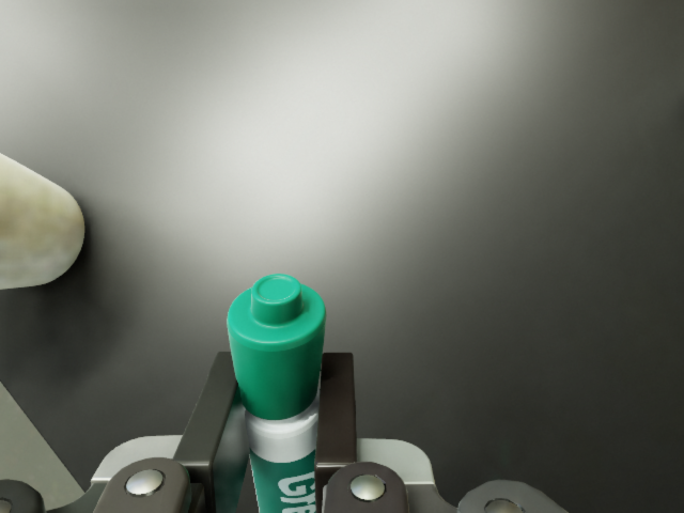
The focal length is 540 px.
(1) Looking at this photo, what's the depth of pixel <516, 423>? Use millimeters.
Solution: 274 millimeters
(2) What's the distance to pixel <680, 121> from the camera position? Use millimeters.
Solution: 278 millimeters
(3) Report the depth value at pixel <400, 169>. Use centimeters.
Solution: 29.6 centimeters
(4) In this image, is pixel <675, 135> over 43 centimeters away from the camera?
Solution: Nope
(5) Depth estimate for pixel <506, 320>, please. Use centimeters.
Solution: 28.0 centimeters
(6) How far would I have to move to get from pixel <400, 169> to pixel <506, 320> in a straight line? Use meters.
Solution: 0.097 meters
